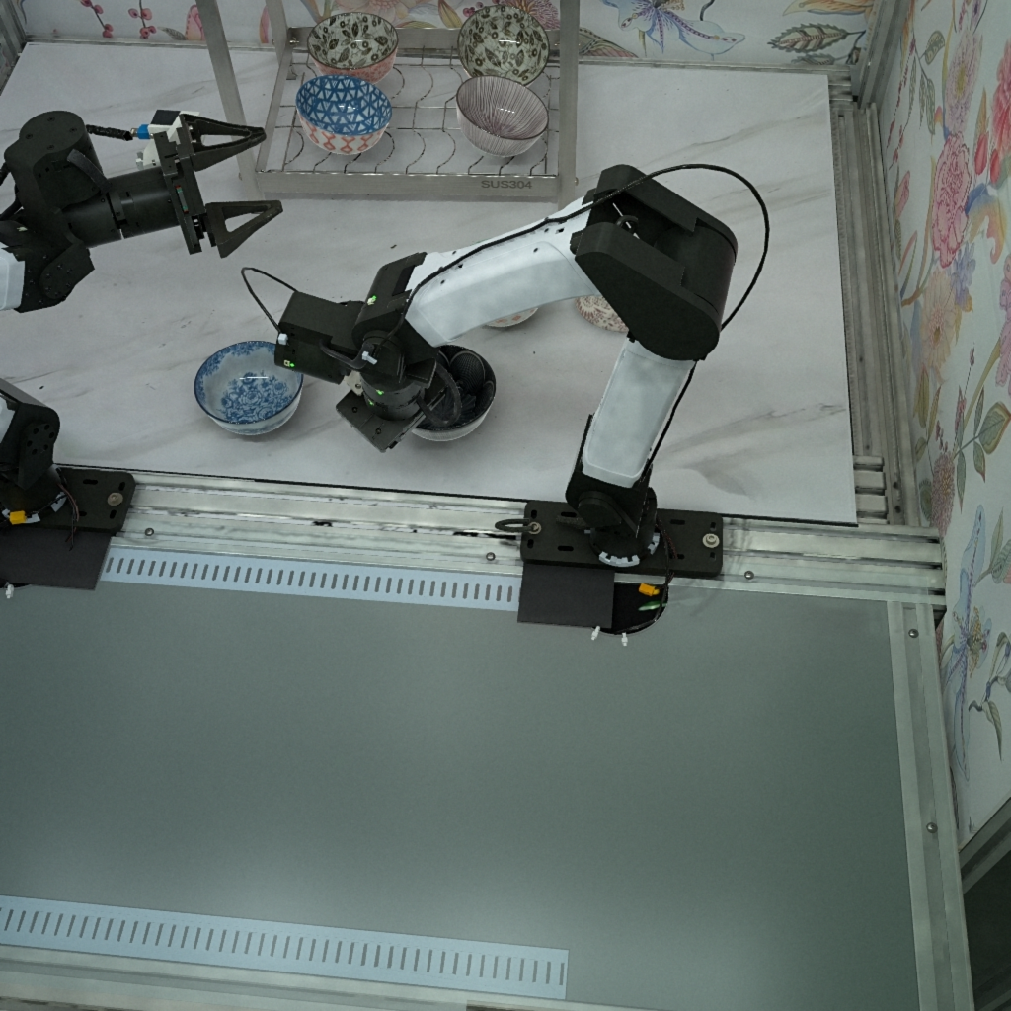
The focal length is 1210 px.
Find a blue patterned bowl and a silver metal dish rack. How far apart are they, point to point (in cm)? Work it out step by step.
Blue patterned bowl: at (344, 119), depth ~ 150.0 cm
Silver metal dish rack: at (438, 38), depth ~ 158.2 cm
Difference in the image plane ~ 17.4 cm
Depth difference = 158.2 - 150.0 = 8.2 cm
Total distance = sqrt(difference in the image plane**2 + depth difference**2) = sqrt(17.4**2 + 8.2**2) = 19.2 cm
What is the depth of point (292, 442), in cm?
129.8
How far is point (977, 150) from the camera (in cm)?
117.4
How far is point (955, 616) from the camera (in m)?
1.140
